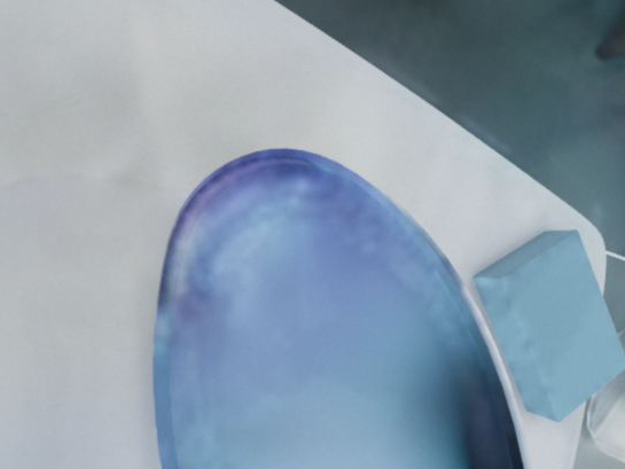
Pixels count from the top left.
I'd like the distance from the camera to the light blue block @ (549, 320). (in inches) No need to be exact. Return JSON.

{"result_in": 18}

I'd like the distance from the camera to the surface at (169, 400). (in inches) No need to be exact. Return JSON.

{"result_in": 14}

I'd like the distance from the camera to the surface at (307, 281). (in inches) No need to be exact. Return JSON.

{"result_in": 10}

I'd like the distance from the camera to the surface at (188, 281). (in inches) No need to be exact. Return JSON.

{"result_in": 13}

I'd like the distance from the camera to the surface at (200, 435). (in inches) No need to be exact. Return JSON.

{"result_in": 13}

